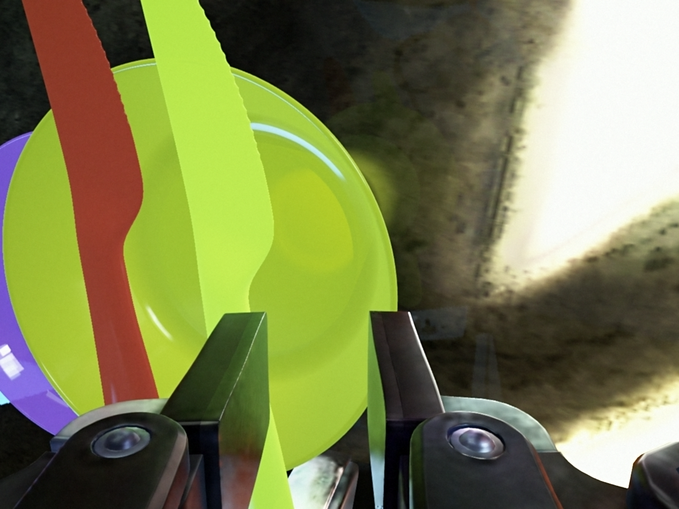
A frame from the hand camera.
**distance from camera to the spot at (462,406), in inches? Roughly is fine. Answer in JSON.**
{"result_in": 3}

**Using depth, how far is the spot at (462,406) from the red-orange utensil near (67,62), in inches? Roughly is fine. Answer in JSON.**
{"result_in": 5}

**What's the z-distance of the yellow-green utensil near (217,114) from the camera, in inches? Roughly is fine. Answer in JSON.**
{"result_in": 5}

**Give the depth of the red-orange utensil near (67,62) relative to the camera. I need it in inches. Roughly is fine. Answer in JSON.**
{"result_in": 5}

